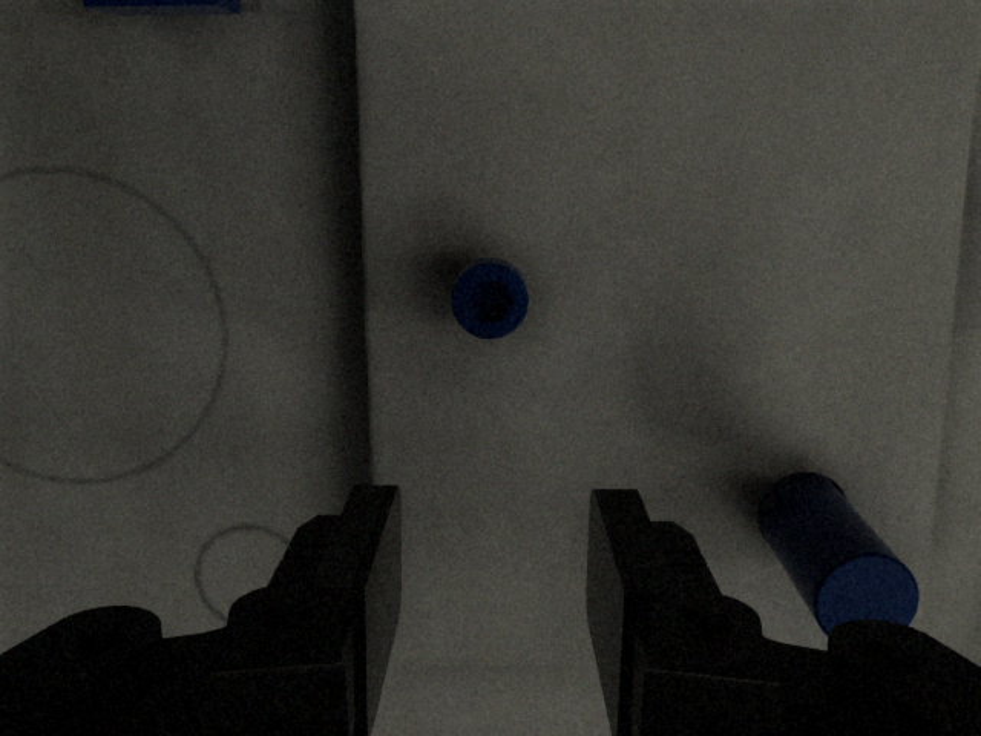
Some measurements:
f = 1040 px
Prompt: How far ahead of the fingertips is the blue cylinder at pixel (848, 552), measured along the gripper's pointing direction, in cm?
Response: The blue cylinder at pixel (848, 552) is 0.6 centimetres ahead.

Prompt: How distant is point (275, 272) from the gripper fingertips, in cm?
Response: About 7.7 centimetres.

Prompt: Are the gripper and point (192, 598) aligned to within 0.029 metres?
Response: no

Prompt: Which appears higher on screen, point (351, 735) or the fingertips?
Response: In the 2D image, the fingertips appear higher than point (351, 735).

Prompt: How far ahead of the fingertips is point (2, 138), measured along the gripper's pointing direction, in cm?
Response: 5.5 centimetres forward.

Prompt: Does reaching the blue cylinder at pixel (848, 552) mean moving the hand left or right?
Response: right

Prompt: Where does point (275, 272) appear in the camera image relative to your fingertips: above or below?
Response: In the camera image, point (275, 272) is above the fingertips.

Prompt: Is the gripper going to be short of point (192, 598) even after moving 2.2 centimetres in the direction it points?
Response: yes

